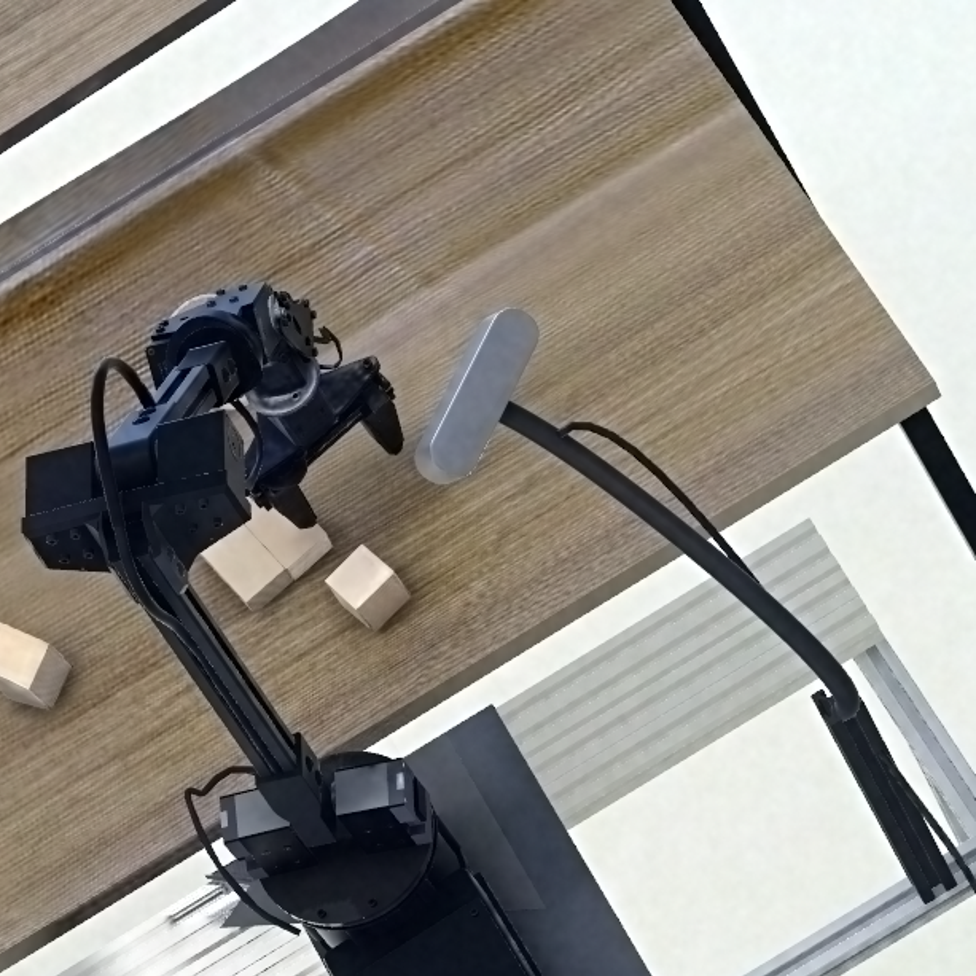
- the block seen at (370, 601) real width: 4 cm
- the block seen at (370, 601) observed depth: 251 cm
